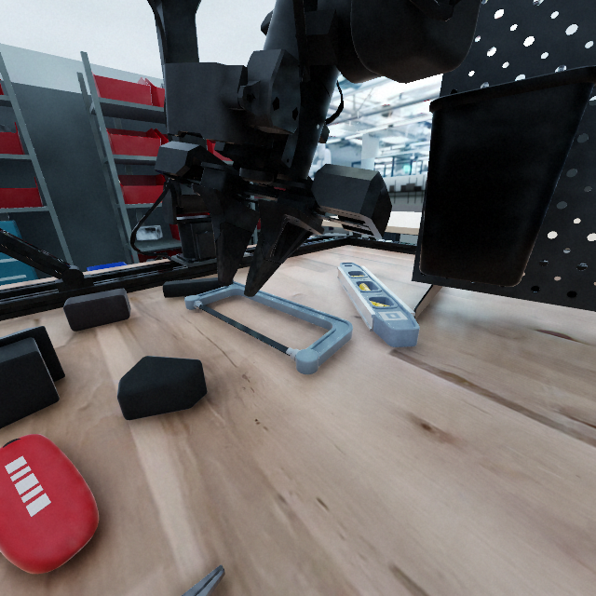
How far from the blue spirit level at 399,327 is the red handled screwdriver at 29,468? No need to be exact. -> 24 cm
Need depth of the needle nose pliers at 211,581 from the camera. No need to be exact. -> 9 cm
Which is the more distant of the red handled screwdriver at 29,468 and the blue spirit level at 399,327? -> The blue spirit level
